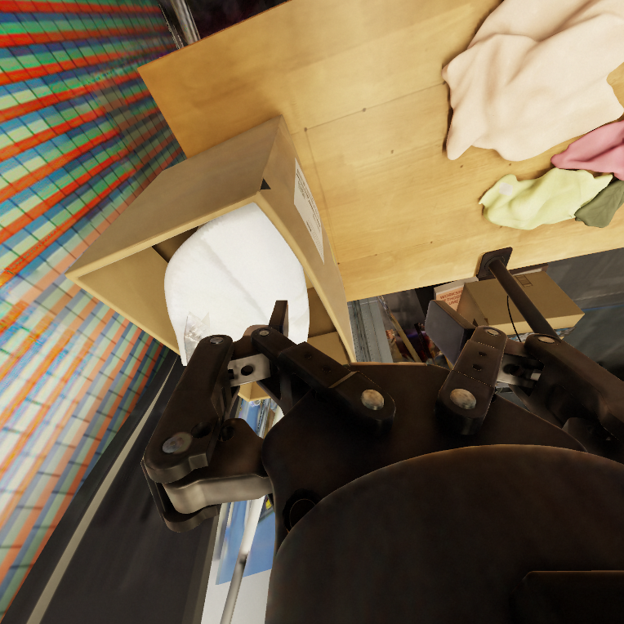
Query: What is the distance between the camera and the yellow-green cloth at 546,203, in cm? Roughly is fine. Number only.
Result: 51
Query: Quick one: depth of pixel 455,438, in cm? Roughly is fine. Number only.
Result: 7
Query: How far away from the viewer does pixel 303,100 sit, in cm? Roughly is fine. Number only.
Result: 42
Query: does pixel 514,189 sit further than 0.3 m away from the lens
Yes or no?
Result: Yes.
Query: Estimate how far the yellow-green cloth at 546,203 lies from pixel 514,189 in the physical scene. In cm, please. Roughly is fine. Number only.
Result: 7
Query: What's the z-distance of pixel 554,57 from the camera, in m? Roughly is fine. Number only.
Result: 0.34
